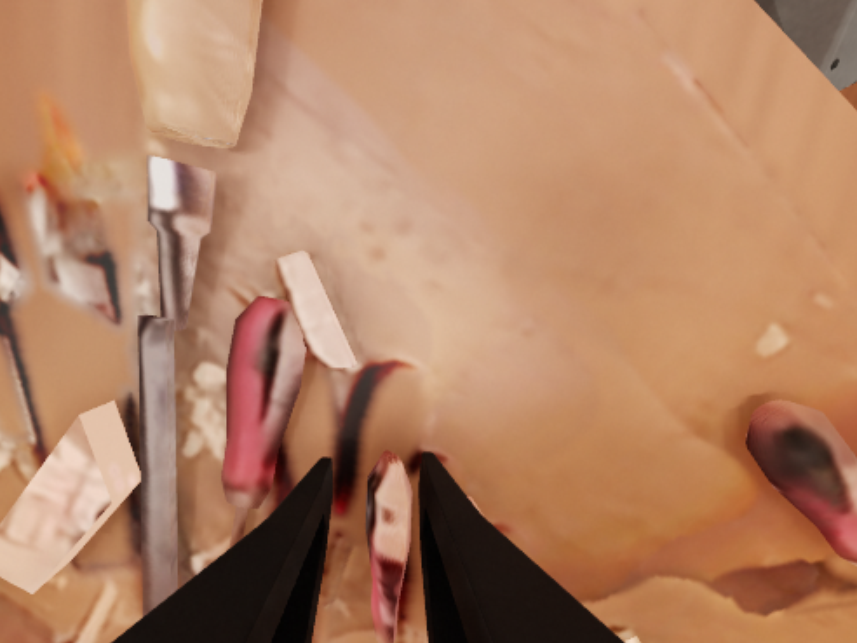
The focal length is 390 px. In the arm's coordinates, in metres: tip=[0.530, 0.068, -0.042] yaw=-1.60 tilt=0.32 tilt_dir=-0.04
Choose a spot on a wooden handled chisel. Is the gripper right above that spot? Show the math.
Wooden handled chisel: pixel (218, 27)
Going straight down, the gripper lands at: (376, 466)
Error right in the image ~ -0.036 m
Error up in the image ~ 0.104 m
Image right, in the arm's axes = (cos(yaw), sin(yaw)) = (cos(-1.60), sin(-1.60)) = (-0.029, -1.000)
Image up, in the arm's axes = (-sin(yaw), cos(yaw)) = (1.000, -0.029)
Move = error right * image right + error up * image up = -0.036 * (-0.029, -1.000) + 0.104 * (1.000, -0.029) = (0.105, 0.033) m
Goal = tip + move = (0.530, 0.068) + (0.105, 0.033) = (0.635, 0.101) m
Distance to move = sqrt(0.105**2 + 0.033**2) = 0.110 m
Lined up (within 0.02 m)? 0.110 >= 0.02, so no
